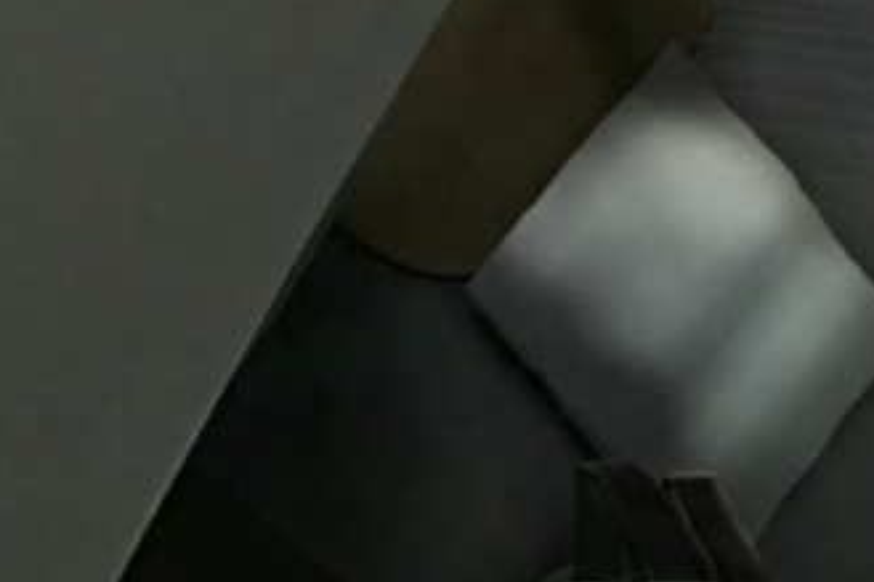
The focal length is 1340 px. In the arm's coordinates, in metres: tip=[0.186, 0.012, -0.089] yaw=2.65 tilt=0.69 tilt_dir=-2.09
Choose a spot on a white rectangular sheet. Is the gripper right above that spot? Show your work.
White rectangular sheet: pixel (676, 309)
Going straight down, the gripper lands at: (643, 568)
Offset right in the picture ≈ 0.008 m
Offset up in the picture ≈ 0.036 m
Picture right, in the arm's axes = (cos(yaw), sin(yaw)) = (cos(2.65), sin(2.65)) = (-0.882, 0.472)
Picture up, in the arm's axes = (-sin(yaw), cos(yaw)) = (-0.472, -0.882)
Move = offset right · picture right + offset up · picture up = 0.008 · (-0.882, 0.472) + 0.036 · (-0.472, -0.882) = (-0.024, -0.028) m
New position = tip + move = (0.186, 0.012) + (-0.024, -0.028) = (0.162, -0.016) m
Length of the move = √((-0.024)² + (-0.028)²) = 0.037 m
Lined up (within 0.02 m)? 0.037 ≥ 0.02, so no
